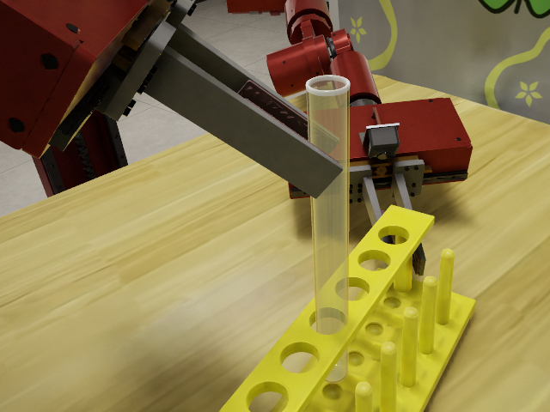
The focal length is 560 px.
point (402, 37) distance from viewpoint: 77.6 centimetres
the clear test tube at pixel (334, 227) distance from viewpoint: 28.2 centimetres
the yellow test tube rack at pixel (403, 360) distance from viewpoint: 35.2 centimetres
point (282, 151) distance from viewpoint: 25.0 centimetres
point (532, 220) distance from viewpoint: 52.0 centimetres
point (415, 397) distance from viewpoint: 35.6 centimetres
nearest pick (point (394, 353), point (112, 84)): point (112, 84)
depth of point (148, 15): 22.0 centimetres
